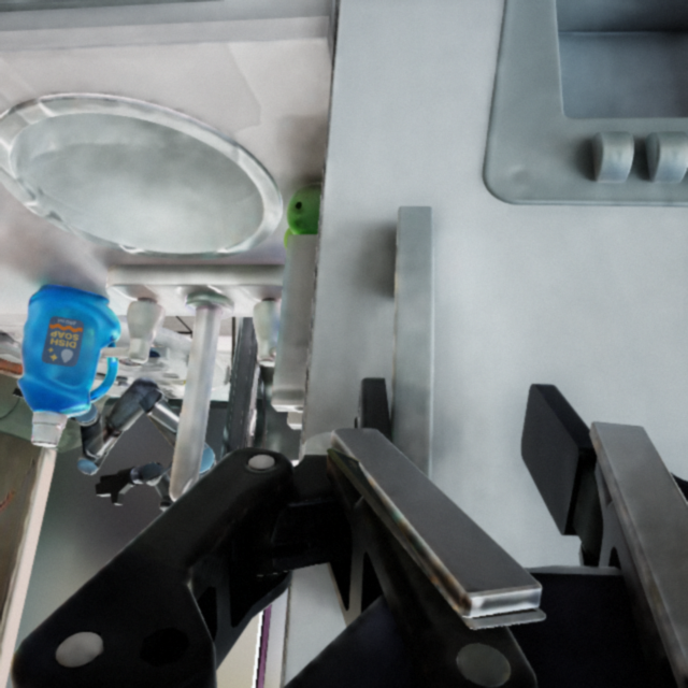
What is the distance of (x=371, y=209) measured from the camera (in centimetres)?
21.9

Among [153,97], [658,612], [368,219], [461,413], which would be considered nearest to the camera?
[658,612]

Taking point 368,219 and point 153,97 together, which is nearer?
point 368,219

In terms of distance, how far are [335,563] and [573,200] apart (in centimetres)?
15.0

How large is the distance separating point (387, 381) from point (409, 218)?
5.1 centimetres

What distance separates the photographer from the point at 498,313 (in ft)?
0.663

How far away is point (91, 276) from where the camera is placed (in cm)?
49.2

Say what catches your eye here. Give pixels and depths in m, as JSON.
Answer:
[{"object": "sink basin", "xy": [88, 189], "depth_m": 0.421}, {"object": "blue soap bottle", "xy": [71, 333], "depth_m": 0.498}]

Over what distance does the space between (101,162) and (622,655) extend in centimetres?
42.5

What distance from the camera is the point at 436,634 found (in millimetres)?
73

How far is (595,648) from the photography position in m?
0.081

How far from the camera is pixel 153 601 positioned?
83 mm

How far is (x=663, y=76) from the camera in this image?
0.276 metres

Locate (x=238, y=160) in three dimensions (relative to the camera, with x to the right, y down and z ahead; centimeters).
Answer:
(-5.7, -9.8, 33.6)

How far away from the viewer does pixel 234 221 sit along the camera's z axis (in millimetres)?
429

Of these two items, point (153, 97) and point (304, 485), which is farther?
point (153, 97)

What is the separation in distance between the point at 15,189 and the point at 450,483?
1.069 feet

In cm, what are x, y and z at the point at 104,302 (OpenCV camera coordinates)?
(-20.0, -3.5, 52.4)
